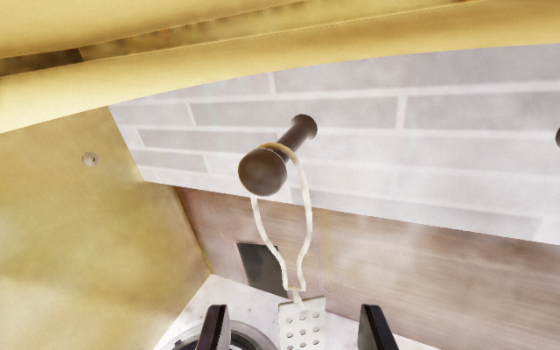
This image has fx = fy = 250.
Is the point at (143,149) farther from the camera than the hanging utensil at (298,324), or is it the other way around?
point at (143,149)
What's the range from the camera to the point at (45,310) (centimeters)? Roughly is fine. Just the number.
16
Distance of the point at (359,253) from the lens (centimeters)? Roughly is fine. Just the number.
18
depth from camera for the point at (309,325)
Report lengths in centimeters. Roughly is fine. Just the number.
15
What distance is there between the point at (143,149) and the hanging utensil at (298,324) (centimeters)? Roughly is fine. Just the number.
16
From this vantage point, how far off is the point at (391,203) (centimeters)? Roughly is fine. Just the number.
12
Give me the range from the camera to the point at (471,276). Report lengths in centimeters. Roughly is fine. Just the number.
16
